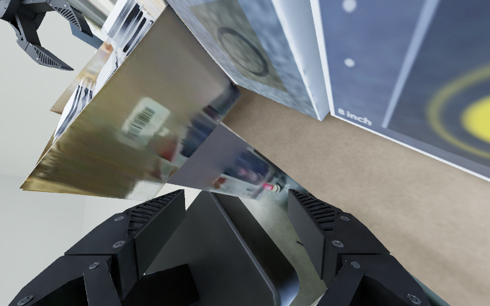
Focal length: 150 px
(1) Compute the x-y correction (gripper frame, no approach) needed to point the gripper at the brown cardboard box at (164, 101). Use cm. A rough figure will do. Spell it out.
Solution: fourteen centimetres to the left / twelve centimetres up
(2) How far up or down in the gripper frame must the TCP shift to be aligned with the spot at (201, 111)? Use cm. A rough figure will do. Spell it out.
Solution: eleven centimetres up
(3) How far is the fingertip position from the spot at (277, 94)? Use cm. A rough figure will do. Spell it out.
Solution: twenty-four centimetres
